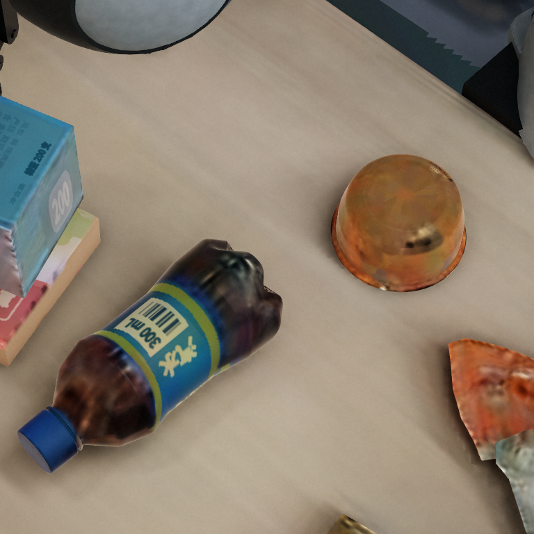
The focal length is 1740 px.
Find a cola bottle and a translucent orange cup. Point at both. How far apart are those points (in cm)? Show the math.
Cola bottle: pixel (133, 381), depth: about 90.8 cm
Translucent orange cup: pixel (379, 208), depth: about 97.9 cm
Difference in the image plane: about 16.5 cm
Depth difference = 97.9 - 90.8 = 7.1 cm
Distance = sqrt(difference in the image plane^2 + depth difference^2) = sqrt(16.5^2 + 7.1^2) = 18.0 cm
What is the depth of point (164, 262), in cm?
101.2
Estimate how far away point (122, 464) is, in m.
0.95
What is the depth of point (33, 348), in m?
0.99
